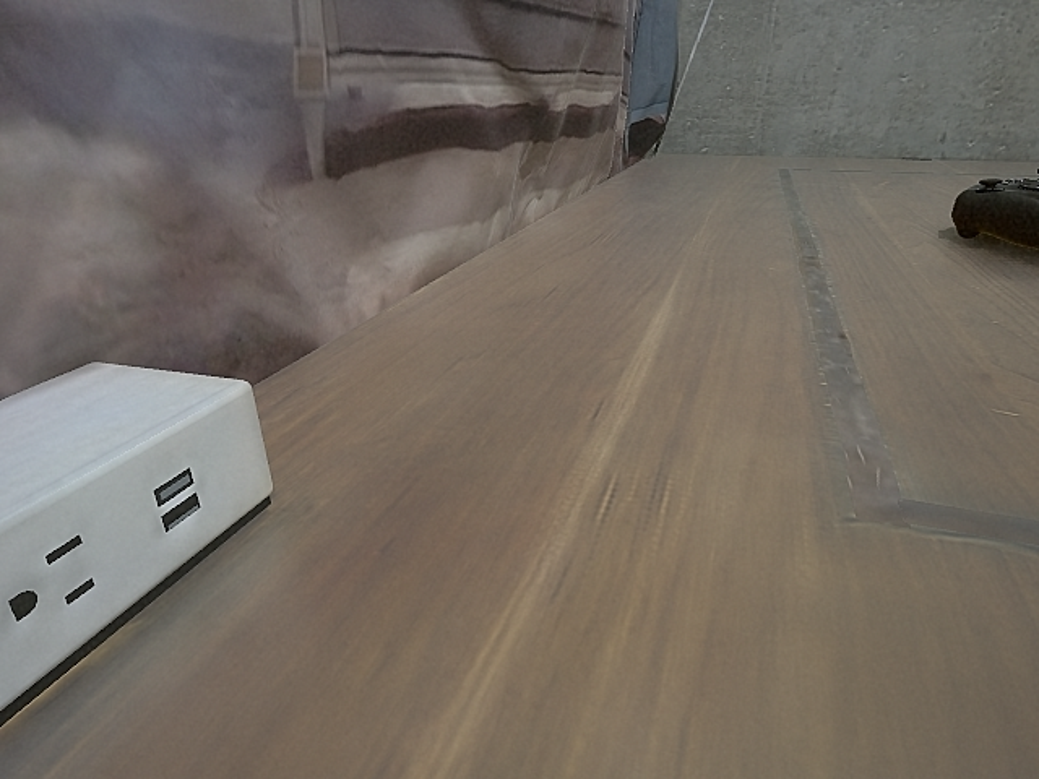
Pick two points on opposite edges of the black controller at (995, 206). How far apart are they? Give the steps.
Physical size ≈ 5.2 cm
Endpoints: (995, 178), (995, 236)
Apparent size = 236 − 178 = 58 px
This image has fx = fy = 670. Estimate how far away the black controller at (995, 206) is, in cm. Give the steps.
Depth = focal length × physical size / apparent size = 670 × 5.2 / 58 = 60.1 cm
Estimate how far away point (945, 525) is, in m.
0.221
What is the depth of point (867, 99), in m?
1.246
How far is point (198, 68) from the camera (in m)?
0.304
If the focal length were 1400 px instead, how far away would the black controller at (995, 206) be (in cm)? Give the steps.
Depth = focal length × physical size / apparent size = 1400 × 5.2 / 58 = 125.5 cm
